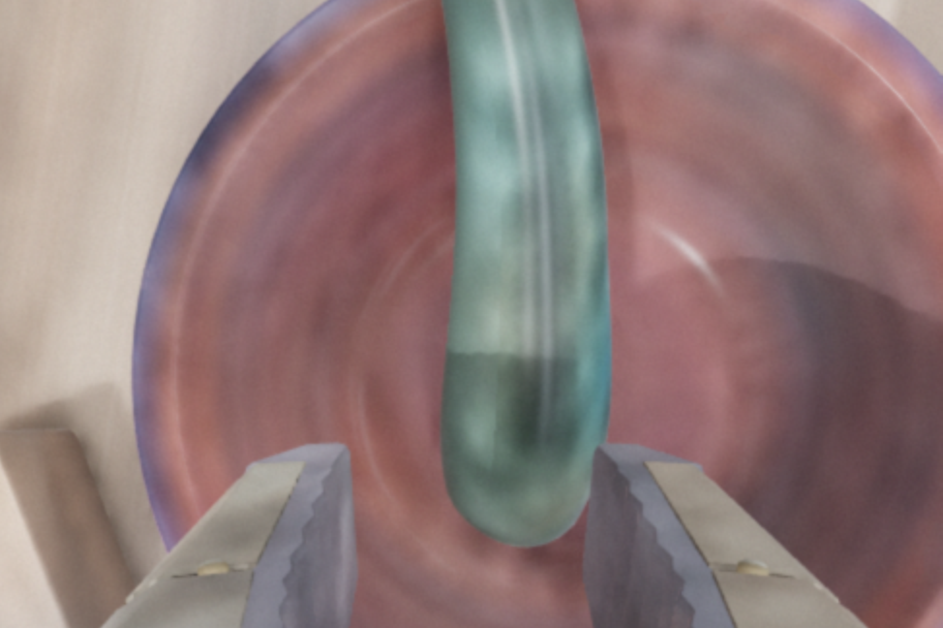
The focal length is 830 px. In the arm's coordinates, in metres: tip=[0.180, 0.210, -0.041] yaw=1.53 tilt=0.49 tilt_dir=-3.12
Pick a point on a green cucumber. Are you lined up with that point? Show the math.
Green cucumber: at (533, 101)
Where the gripper would land: (472, 485)
Offset right in the picture ≈ 0.010 m
Offset up in the picture ≈ 0.065 m
Picture right, in the arm's axes = (cos(yaw), sin(yaw)) = (cos(1.53), sin(1.53)) = (0.041, 0.999)
Picture up, in the arm's axes = (-sin(yaw), cos(yaw)) = (-0.999, 0.041)
Move = offset right × picture right + offset up × picture up = 0.010 × (0.041, 0.999) + 0.065 × (-0.999, 0.041) = (-0.065, 0.013) m
Target = tip + move = (0.180, 0.210) + (-0.065, 0.013) = (0.115, 0.223) m
Length of the move = √((-0.065)² + 0.013²) = 0.066 m
Lined up (within 0.02 m)? 0.066 ≥ 0.02, so no
